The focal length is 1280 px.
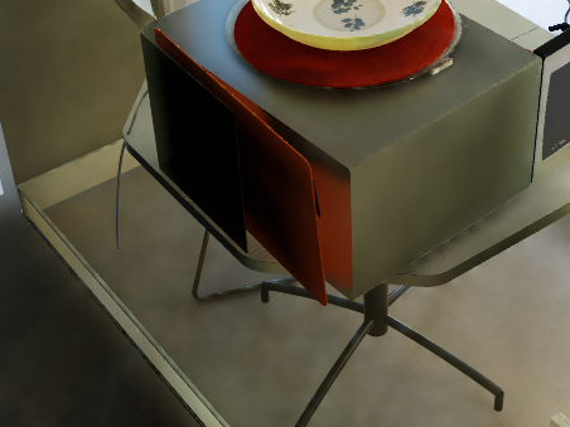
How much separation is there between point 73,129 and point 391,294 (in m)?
0.99

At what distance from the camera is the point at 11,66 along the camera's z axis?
3.16 meters

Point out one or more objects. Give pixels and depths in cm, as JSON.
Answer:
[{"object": "bowl", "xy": [399, 3], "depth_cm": 220.0}]

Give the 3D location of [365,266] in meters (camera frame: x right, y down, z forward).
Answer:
(0.129, 0.085, 2.061)

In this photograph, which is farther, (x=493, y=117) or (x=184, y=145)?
(x=184, y=145)

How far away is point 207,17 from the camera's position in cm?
224.0

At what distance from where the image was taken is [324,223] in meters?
2.04

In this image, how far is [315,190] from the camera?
1923 mm

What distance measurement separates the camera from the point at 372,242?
6.695ft

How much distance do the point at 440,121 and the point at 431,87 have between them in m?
0.08

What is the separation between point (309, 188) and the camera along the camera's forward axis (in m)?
1.93

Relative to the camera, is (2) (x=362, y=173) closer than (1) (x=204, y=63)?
Yes

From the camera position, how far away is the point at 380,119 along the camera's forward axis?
1995 mm

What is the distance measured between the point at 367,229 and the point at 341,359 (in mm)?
894

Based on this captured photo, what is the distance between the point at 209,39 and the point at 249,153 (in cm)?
24.5

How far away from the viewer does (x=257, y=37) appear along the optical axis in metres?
2.17

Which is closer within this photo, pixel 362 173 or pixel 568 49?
pixel 362 173

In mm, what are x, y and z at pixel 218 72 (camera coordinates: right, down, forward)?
(-110, -234, 2111)
